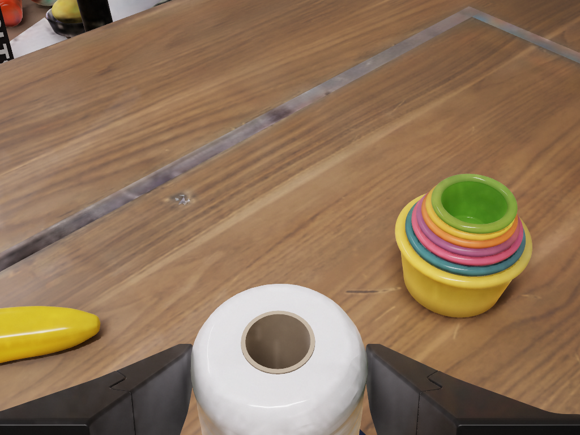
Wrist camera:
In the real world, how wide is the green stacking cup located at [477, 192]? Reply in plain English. Maybe 5.1 centimeters.
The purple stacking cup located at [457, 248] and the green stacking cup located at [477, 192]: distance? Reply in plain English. Looks like 5.0 centimeters.
